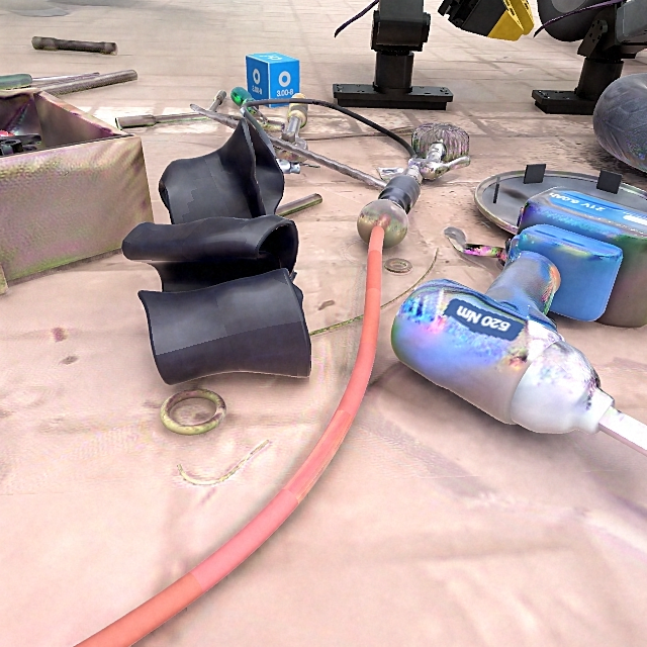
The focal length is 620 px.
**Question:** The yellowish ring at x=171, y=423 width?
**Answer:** 3.9cm.

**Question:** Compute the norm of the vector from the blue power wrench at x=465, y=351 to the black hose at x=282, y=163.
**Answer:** 41.3cm.

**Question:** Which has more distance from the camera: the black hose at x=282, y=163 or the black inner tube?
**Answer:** The black hose.

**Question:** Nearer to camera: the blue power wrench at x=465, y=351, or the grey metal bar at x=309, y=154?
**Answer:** The blue power wrench.

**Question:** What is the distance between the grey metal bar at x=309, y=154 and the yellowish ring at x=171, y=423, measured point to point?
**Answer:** 46.9cm.

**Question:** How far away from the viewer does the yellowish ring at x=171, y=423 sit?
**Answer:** 36.2cm.

